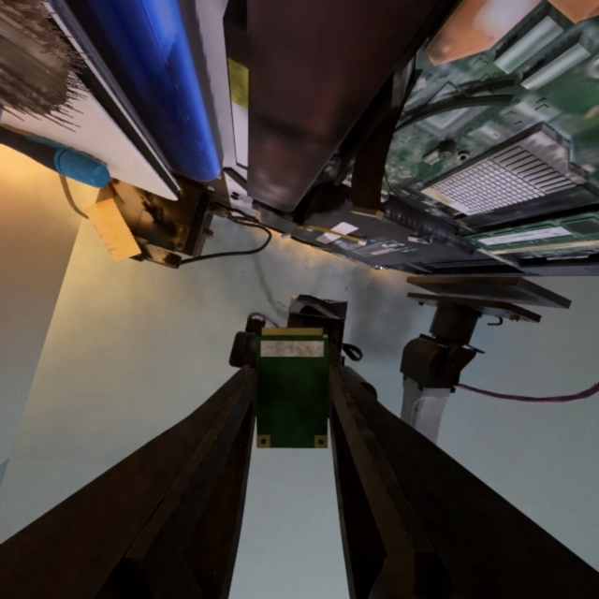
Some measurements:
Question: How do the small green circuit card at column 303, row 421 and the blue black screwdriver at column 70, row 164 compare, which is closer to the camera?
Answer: The small green circuit card.

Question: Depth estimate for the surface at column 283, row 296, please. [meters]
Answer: Around 0.475 m.

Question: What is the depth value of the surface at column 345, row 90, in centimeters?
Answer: Around 7.6 cm.

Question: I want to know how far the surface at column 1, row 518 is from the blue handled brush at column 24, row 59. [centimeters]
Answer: Around 71.9 cm.

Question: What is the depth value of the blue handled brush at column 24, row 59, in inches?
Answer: Around 2.0 in.

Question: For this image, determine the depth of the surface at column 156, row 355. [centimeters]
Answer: Around 42.9 cm.

